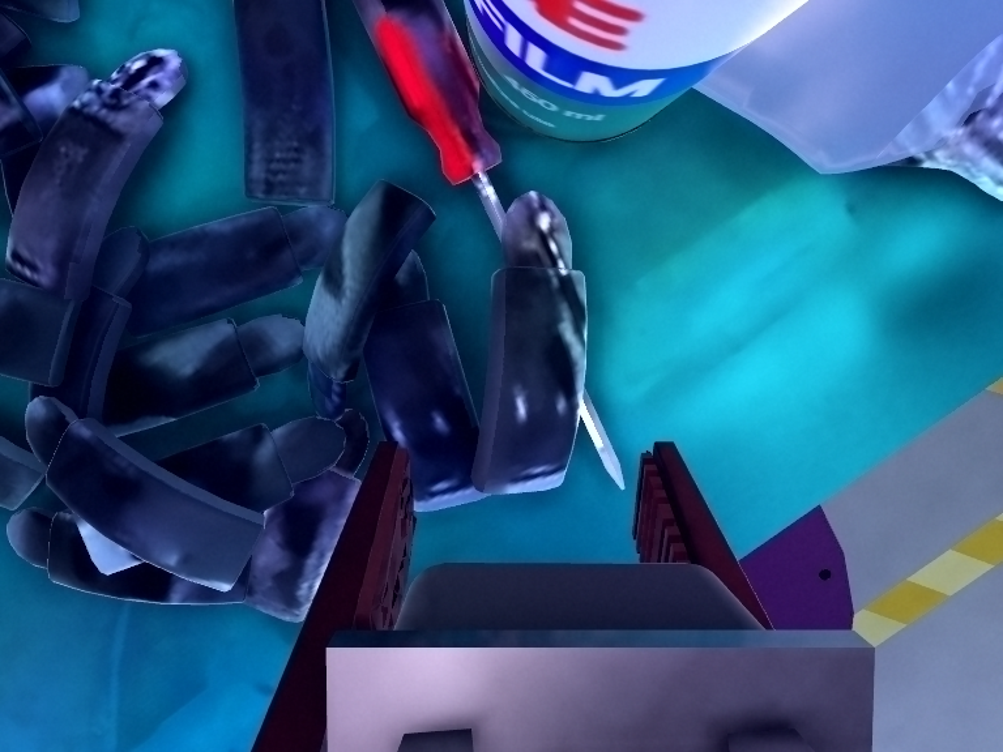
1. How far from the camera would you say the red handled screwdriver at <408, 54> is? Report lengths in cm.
Roughly 17 cm.
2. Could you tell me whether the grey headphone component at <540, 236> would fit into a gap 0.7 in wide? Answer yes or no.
no
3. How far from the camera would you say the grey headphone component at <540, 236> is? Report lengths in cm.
It's roughly 19 cm from the lens.
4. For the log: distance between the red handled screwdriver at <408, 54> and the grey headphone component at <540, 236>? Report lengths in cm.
approx 6 cm
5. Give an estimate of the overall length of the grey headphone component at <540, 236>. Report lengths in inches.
Somewhere around 3 in.
